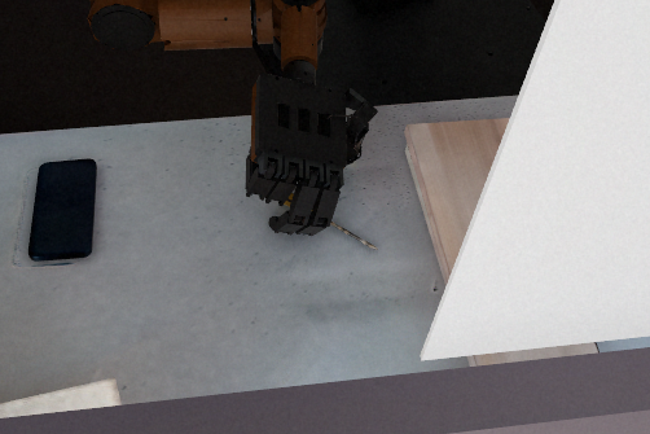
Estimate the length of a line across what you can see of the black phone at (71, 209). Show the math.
Actual span ≈ 8.7 cm
Edges: (33, 208), (94, 211)
Span in pixels = √((94 − 33)² + (211 − 208)²) = 61 px
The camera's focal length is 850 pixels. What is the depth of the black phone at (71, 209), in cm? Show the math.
Depth = focal length × actual span / span in pixels = 850 × 8.7 / 61 = 121.2 cm
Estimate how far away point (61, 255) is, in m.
1.192
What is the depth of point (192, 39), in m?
1.248
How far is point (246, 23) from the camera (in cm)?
123.6
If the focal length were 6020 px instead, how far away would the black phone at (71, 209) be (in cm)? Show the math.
Depth = focal length × actual span / span in pixels = 6020 × 8.7 / 61 = 858.6 cm
